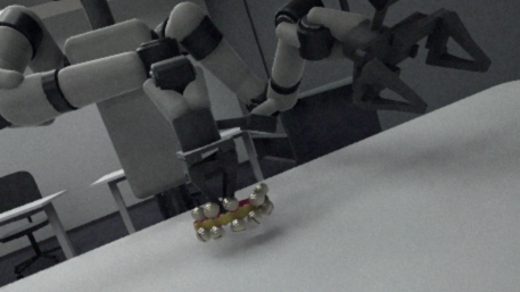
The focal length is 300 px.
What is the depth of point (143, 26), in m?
0.69
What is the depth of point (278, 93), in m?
0.64
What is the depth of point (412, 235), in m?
0.27
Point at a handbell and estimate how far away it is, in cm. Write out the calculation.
Position in the image: (205, 227)
Edges: (194, 229), (270, 201)
Apparent size = sqrt((270 - 194)^2 + (229 - 201)^2) = 81 px
True size: about 10.0 cm
Depth = focal length * true size / apparent size = 300 * 10.0 / 81 = 37.0 cm
